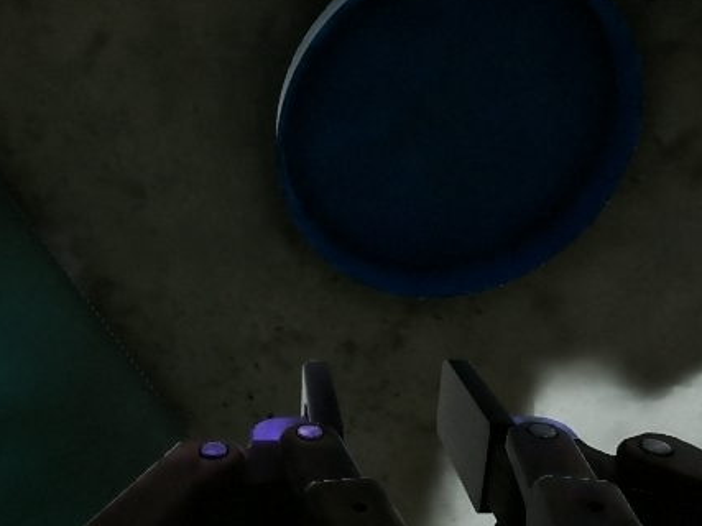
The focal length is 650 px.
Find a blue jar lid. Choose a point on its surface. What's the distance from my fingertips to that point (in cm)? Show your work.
Where the fingertips would meet: at (382, 394), depth ≈ 17.1 cm
Blue jar lid: at (441, 186), depth ≈ 19.5 cm
Ahead = object depth - fingertip depth = 19.5 - 17.1 = 2.4 cm
Right of the fingertips ≈ 2.2 cm
Down from the fingertips ≈ -5.9 cm
Total distance = √(ahead² + right² + down²) = √(2.4² + 2.2² + (-5.9)²) = 6.7 cm
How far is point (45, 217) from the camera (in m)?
0.206
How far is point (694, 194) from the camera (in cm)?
19.7
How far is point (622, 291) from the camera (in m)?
0.217
